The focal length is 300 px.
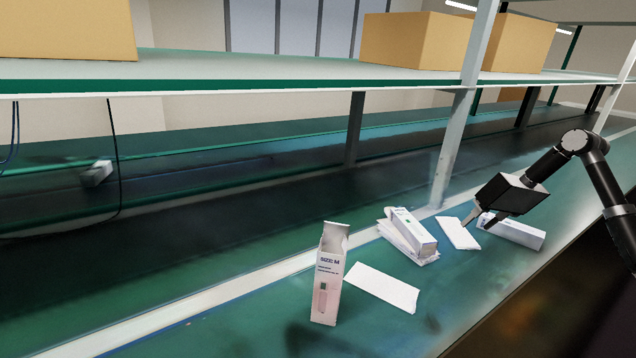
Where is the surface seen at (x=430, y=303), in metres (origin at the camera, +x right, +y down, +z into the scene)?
(0.250, 0.277, 0.664)

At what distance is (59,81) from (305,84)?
37.2 centimetres

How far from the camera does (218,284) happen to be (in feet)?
2.20

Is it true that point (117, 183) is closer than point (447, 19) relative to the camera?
Yes

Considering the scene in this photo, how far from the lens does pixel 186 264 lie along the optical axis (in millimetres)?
719

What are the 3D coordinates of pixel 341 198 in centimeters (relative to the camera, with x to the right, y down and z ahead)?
(8.7, 7.1, 108.9)

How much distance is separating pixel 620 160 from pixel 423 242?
1.92m

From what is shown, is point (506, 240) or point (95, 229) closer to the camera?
point (95, 229)

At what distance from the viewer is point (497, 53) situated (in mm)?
1454

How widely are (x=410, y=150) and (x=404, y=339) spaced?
47.71 inches

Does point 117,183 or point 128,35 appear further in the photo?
point 117,183

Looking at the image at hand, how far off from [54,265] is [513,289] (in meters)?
1.08

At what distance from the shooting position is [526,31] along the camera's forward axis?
4.930ft

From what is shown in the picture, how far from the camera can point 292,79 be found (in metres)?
0.57

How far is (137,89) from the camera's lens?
0.43 meters

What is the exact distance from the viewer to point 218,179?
112.3cm

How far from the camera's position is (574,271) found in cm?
197.2
